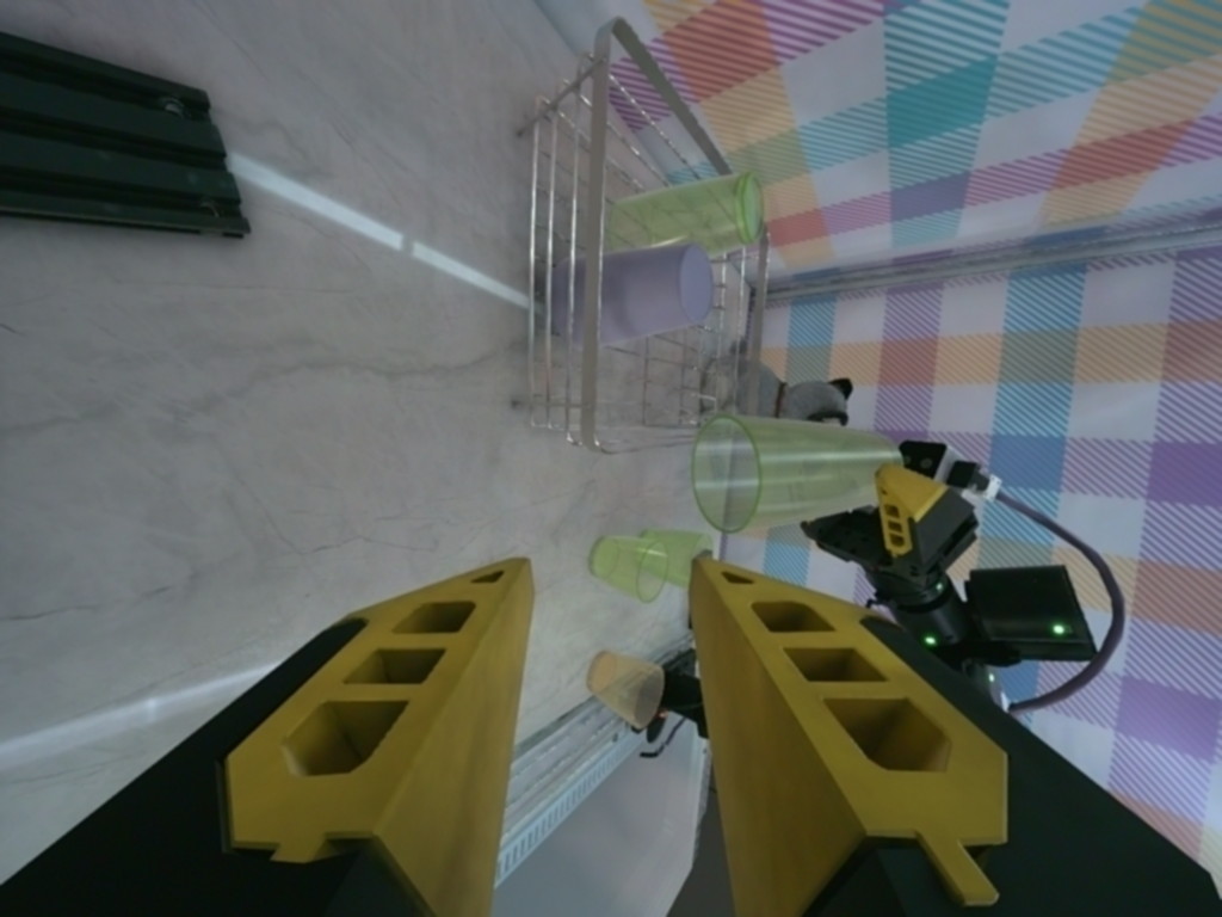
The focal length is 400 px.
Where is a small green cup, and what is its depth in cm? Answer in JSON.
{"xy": [629, 573], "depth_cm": 45.4}
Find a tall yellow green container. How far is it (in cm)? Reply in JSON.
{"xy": [740, 454], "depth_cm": 33.0}
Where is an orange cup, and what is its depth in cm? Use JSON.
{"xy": [635, 689], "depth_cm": 47.5}
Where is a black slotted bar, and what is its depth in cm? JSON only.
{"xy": [96, 151], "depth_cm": 16.8}
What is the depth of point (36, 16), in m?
0.17
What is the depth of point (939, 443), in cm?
34.6
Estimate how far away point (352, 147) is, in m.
0.26
